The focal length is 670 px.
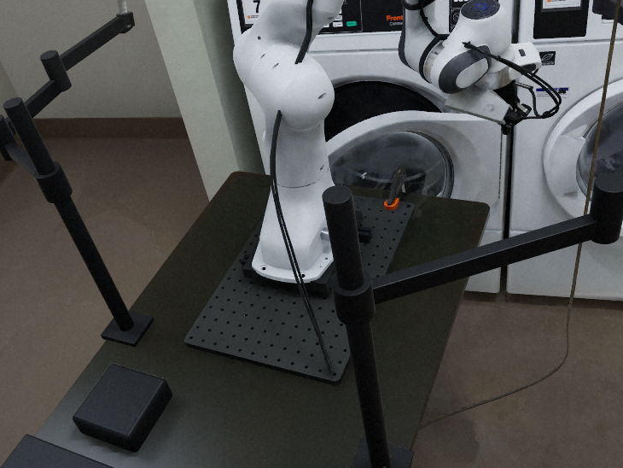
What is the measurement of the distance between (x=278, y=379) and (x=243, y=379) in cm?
6.1

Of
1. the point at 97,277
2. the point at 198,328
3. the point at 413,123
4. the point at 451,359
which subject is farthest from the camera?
the point at 451,359

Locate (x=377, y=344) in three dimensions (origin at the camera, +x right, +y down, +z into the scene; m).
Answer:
(0.111, 0.188, 1.148)

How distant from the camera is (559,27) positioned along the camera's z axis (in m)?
1.510

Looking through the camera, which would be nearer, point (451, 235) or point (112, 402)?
point (112, 402)

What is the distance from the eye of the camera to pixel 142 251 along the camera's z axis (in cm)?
259.6

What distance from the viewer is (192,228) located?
1454 millimetres

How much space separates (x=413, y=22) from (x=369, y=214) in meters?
0.384

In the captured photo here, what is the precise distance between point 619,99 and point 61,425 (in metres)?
1.352

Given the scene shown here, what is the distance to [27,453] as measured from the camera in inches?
38.48

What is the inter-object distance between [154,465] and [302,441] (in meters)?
0.235

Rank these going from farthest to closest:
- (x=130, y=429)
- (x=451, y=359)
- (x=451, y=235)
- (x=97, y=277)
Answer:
(x=451, y=359)
(x=451, y=235)
(x=97, y=277)
(x=130, y=429)

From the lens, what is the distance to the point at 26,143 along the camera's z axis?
95.7 cm

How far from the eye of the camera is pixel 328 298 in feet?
4.021

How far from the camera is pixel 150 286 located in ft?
4.387

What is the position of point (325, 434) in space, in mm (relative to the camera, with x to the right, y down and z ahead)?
(21, 309, 1035)

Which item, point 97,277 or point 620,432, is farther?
point 620,432

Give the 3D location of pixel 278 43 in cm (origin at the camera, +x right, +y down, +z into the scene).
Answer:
(-5.3, -30.3, 106.6)

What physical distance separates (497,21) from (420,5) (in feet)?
0.470

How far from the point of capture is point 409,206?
1387 mm

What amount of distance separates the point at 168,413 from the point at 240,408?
0.123 m

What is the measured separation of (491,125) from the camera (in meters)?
1.658
